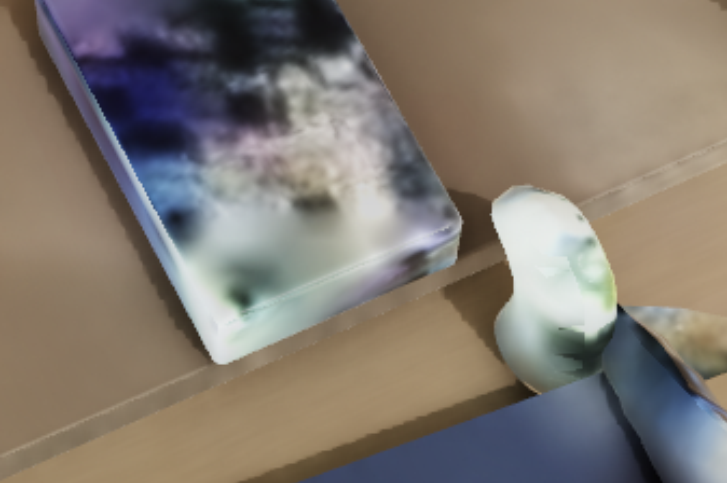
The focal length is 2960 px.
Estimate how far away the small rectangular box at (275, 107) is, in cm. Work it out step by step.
Physical size ≈ 7.7 cm
Endpoints: (123, 189), (369, 58)
Size in the image = √((369 - 123)² + (189 - 58)²) = 279 px
Depth = focal length · physical size / size in the image = 2960 · 7.7 / 279 = 81.7 cm
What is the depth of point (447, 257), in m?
0.824
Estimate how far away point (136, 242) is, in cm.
82.3
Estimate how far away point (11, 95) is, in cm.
83.6
